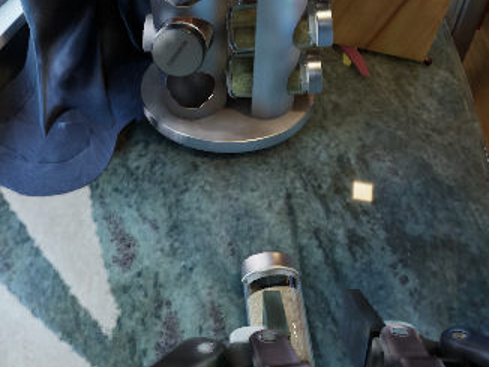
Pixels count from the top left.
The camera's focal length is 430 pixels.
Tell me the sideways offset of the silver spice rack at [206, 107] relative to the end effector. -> Best guess: 6.0 cm to the left.
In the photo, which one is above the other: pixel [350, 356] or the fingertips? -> The fingertips appear above pixel [350, 356] in the photo.
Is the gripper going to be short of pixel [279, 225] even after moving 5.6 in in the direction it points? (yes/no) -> yes
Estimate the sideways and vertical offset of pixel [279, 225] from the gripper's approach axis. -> Shift 0.9 cm to the right and 1.4 cm down.
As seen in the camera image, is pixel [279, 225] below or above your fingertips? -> In the camera image, pixel [279, 225] is above the fingertips.
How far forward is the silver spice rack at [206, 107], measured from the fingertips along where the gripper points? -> Roughly 26.5 cm ahead of the tips.
